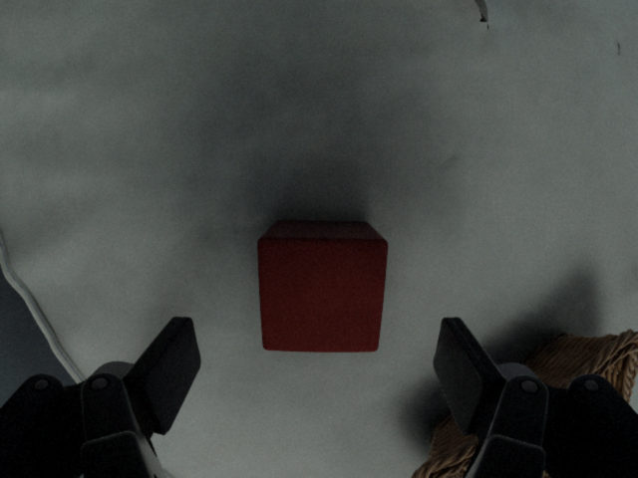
distance the red cube near column 336, row 264 to the surface at column 110, row 259	15.4 centimeters
the red cube near column 336, row 264 depth from viewpoint	11.1 centimeters
the surface at column 0, row 183 depth from viewpoint	14.8 centimeters
lens-to-surface at column 78, row 60 distance	13.2 centimeters
measured distance the surface at column 180, row 30 to the surface at column 440, row 267	21.0 centimeters
the surface at column 440, row 267 depth estimate	16.4 centimeters
measured depth of the surface at column 446, row 280	16.5 centimeters
distance the surface at column 0, row 183 to the surface at column 446, row 280	36.1 centimeters
